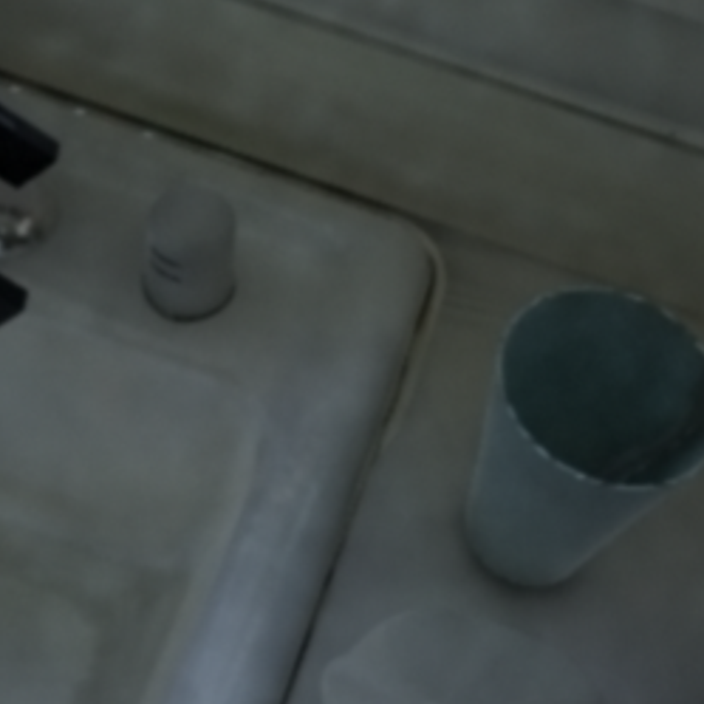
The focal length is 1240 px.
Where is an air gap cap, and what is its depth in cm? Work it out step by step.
Position in the image: (188, 270)
Edges: (186, 322), (192, 184)
Size in the image = sqrt((192 - 186)**2 + (322 - 184)**2) = 138 px
Physical size ~ 6.8 cm
Depth = focal length * physical size / size in the image = 1240 * 6.8 / 138 = 61.1 cm
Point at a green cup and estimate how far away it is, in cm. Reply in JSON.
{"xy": [597, 363], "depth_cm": 52.3}
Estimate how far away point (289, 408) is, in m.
0.572
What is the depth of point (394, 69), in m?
0.625
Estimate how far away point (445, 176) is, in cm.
67.1
